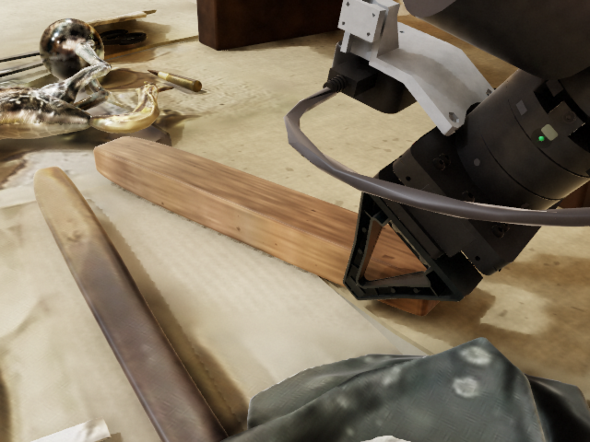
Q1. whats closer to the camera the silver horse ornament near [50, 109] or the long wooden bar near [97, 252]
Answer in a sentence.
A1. Of the silver horse ornament near [50, 109] and the long wooden bar near [97, 252], the lower depth value goes to the long wooden bar.

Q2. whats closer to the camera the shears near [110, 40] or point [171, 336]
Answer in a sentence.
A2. Of the shears near [110, 40] and point [171, 336], the lower depth value goes to point [171, 336].

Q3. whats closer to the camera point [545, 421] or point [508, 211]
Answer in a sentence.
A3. Of point [545, 421] and point [508, 211], the lower depth value goes to point [508, 211].

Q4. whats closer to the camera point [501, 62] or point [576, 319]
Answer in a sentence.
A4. Of point [501, 62] and point [576, 319], the lower depth value goes to point [576, 319].

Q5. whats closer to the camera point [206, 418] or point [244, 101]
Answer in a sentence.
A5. Of point [206, 418] and point [244, 101], the lower depth value goes to point [206, 418].

